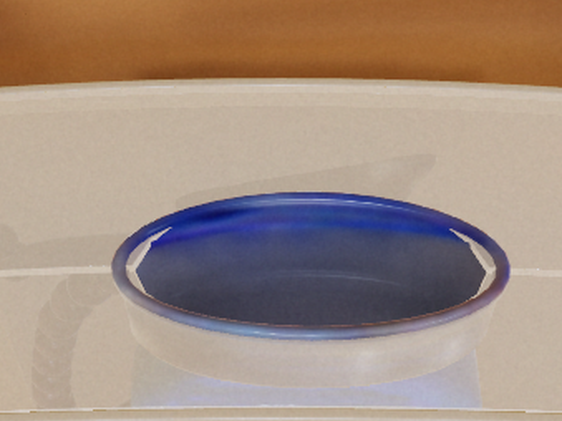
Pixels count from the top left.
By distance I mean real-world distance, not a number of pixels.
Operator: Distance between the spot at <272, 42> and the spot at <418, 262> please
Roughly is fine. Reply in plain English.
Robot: distance from the spot at <272, 42> to the spot at <418, 262> is roughly 4 cm
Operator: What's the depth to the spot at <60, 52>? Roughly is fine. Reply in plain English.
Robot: The camera's distance to the spot at <60, 52> comes out to 17 cm.
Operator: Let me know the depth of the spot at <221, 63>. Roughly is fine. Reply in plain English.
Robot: The spot at <221, 63> is at a depth of 17 cm.
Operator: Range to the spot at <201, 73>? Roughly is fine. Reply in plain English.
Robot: The picture puts the spot at <201, 73> at a depth of 18 cm.
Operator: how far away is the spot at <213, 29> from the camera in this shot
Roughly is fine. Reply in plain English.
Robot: The z-distance from the camera to the spot at <213, 29> is 17 cm.
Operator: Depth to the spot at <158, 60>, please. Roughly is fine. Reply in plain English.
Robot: From where the picture was taken, the spot at <158, 60> is about 17 cm away.
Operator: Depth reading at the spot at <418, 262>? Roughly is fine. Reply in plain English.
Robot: The camera sees the spot at <418, 262> at a depth of 16 cm.
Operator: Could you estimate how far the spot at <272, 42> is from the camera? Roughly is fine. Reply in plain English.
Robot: The spot at <272, 42> appears at a camera distance of 17 cm.
